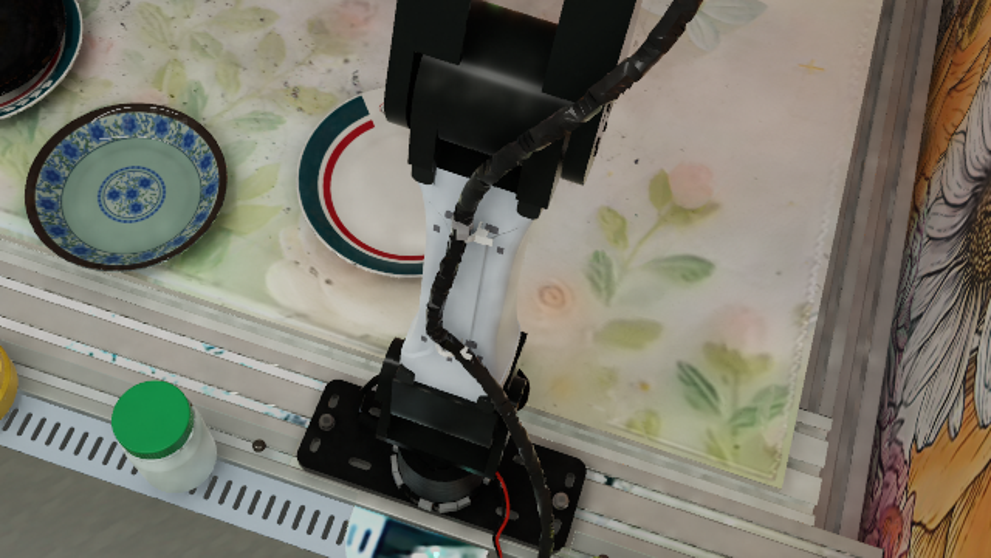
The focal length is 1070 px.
The breadth of the blue patterned plate at (115, 166) is about 154 millimeters.
The segment joining the blue patterned plate at (115, 166) and the yellow round jar at (10, 380) has a length of 194 millimeters.
Of the white bottle at (197, 459) and the blue patterned plate at (115, 166), the one nearer the lens is the white bottle.
From the look of it, the yellow round jar at (10, 380) is 752 millimeters from the camera.
